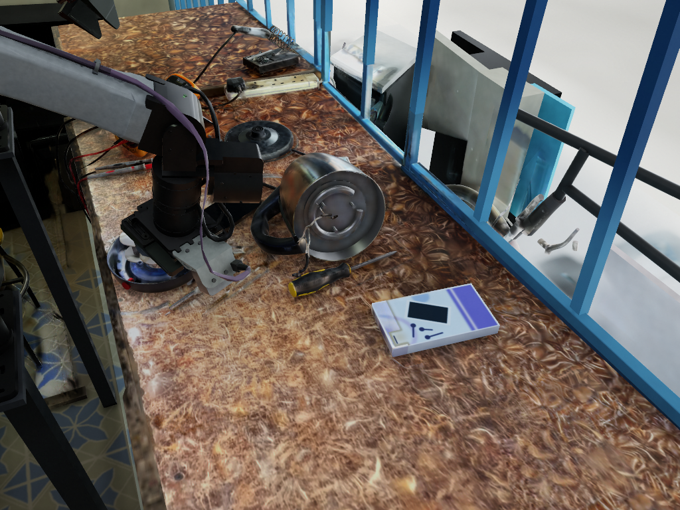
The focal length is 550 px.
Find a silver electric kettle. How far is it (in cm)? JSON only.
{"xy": [335, 213], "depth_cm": 87.0}
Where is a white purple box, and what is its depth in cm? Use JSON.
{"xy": [459, 307], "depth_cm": 81.5}
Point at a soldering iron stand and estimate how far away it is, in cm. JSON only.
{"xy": [285, 56], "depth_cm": 142.5}
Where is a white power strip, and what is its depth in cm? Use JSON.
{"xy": [274, 87], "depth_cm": 132.8}
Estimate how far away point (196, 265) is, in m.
0.68
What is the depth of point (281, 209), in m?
0.90
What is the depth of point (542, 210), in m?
1.48
